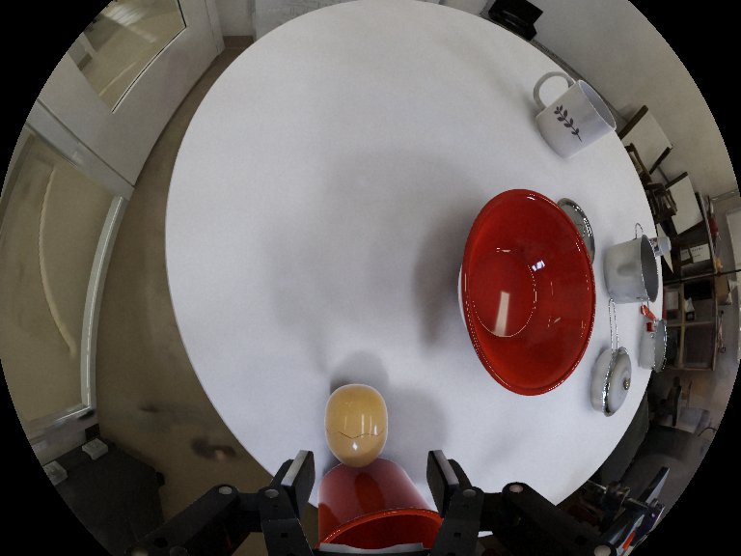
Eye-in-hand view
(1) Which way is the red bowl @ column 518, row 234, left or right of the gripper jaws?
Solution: right
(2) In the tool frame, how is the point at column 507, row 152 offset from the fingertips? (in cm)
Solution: right by 16.1 cm, up by 26.4 cm and forward by 9.7 cm
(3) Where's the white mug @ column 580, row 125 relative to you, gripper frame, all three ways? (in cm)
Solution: right by 26.5 cm, up by 30.5 cm and forward by 5.1 cm
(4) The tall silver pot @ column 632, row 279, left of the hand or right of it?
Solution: right
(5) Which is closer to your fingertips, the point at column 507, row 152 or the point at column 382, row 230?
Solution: the point at column 382, row 230
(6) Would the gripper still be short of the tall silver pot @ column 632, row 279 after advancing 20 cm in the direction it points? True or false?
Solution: false
